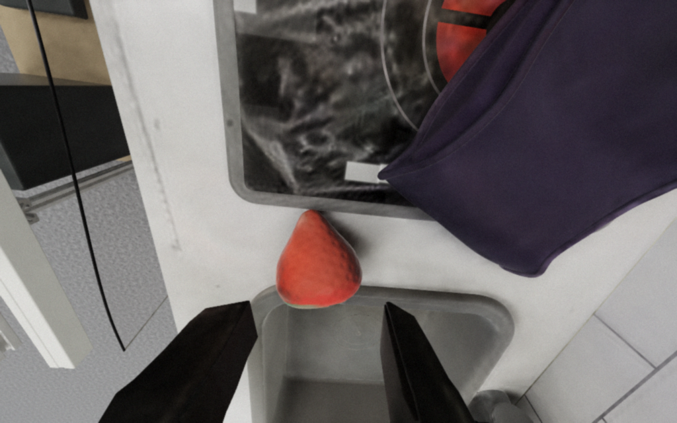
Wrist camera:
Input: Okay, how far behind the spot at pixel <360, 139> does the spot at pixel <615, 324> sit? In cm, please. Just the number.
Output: 4.6
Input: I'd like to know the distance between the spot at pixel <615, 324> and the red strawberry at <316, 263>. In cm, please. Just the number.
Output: 19.1
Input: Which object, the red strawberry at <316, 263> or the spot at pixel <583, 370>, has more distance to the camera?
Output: spot at pixel <583, 370>
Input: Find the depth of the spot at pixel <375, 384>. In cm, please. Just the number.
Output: 29.9
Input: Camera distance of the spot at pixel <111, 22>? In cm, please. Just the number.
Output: 8.7
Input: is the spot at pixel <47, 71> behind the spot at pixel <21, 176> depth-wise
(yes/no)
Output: No.
